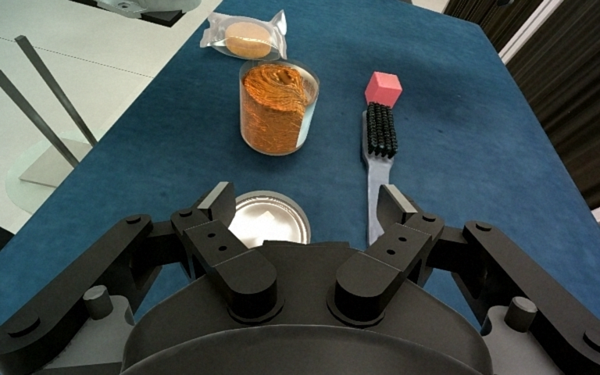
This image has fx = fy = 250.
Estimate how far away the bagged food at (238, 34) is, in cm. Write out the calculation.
Physical size ≈ 12.9 cm
Edges: (203, 35), (285, 33)
Size in the image = √((285 - 203)² + (35 - 33)²) = 82 px
Depth = focal length × physical size / size in the image = 250 × 12.9 / 82 = 39.3 cm
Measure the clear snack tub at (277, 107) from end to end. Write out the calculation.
Physical size ≈ 10.7 cm
Edges: (279, 55), (279, 155)
Size in the image = 155 - 55 = 100 px
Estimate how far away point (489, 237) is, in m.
0.091
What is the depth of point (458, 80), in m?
0.473
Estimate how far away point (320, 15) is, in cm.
52.2
